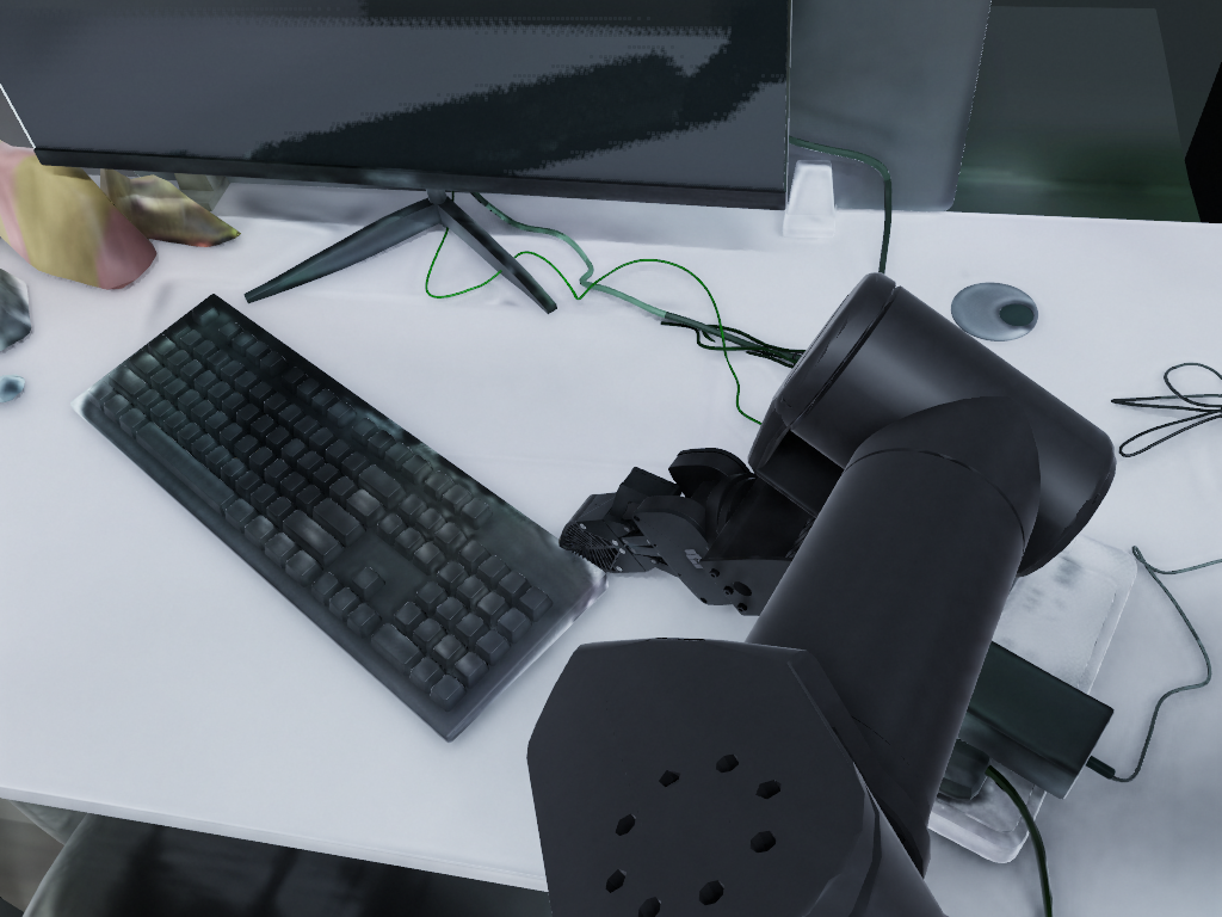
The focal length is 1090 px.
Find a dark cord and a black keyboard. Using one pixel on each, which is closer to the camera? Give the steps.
Dark cord: pixel (1044, 886), depth ≈ 56.0 cm
Black keyboard: pixel (245, 454), depth ≈ 80.5 cm
Depths: 56.0 < 80.5
Closer to the camera: dark cord
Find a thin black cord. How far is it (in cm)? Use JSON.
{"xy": [1110, 775], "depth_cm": 57.8}
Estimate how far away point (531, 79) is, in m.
0.766
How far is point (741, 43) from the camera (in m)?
0.715
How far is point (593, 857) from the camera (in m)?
0.249
